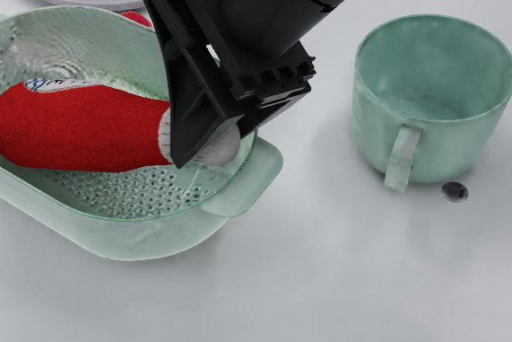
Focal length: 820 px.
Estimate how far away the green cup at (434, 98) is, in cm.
68.8
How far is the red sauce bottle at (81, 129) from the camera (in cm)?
63.8
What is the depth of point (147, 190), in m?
0.679
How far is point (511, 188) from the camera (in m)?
0.662
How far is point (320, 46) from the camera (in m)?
0.781
